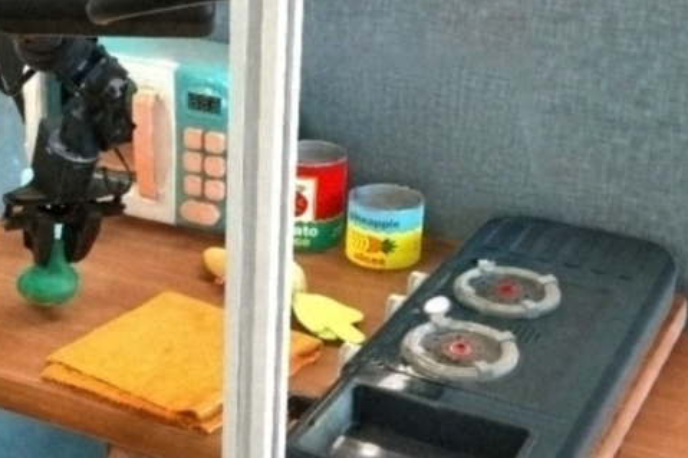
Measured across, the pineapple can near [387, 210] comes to 6.6cm.
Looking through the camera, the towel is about 103.8cm away.
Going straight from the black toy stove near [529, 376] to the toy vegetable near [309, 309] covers 21.1cm.
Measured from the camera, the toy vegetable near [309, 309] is 111.4cm away.
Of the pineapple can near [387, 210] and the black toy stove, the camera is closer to the black toy stove.
